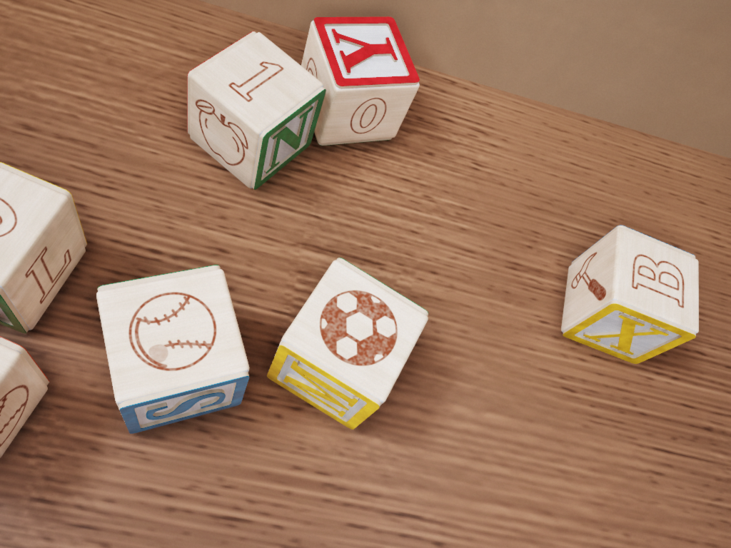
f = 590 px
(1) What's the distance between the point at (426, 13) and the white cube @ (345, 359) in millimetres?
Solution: About 140 mm apart.
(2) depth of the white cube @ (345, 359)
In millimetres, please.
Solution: Its depth is about 146 mm.
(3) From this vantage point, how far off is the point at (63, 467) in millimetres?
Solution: Depth: 146 mm.
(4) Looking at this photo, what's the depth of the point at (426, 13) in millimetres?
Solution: About 218 mm from the camera.
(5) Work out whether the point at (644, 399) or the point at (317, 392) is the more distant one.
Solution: The point at (644, 399) is deeper.
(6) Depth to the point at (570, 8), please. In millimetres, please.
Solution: Around 209 mm.
